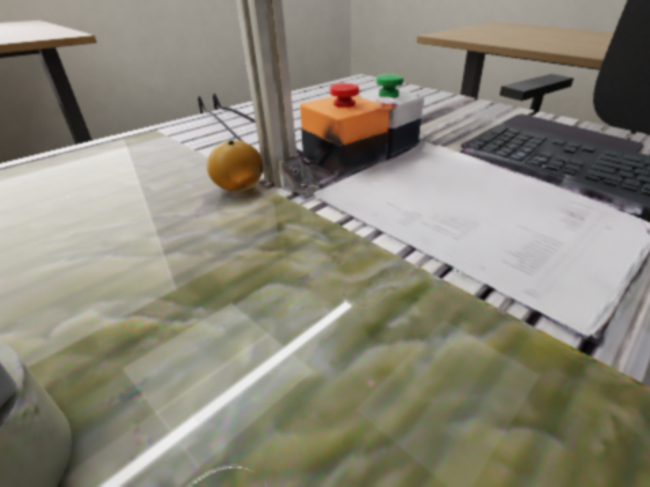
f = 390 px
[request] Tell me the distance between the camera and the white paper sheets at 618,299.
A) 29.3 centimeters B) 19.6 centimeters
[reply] A
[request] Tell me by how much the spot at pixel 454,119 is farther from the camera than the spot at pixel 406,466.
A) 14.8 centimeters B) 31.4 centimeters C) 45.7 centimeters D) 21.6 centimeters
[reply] C
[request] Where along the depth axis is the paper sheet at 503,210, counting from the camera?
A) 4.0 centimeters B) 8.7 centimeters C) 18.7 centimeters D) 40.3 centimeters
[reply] D
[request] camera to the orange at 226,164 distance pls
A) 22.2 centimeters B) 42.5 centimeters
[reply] B
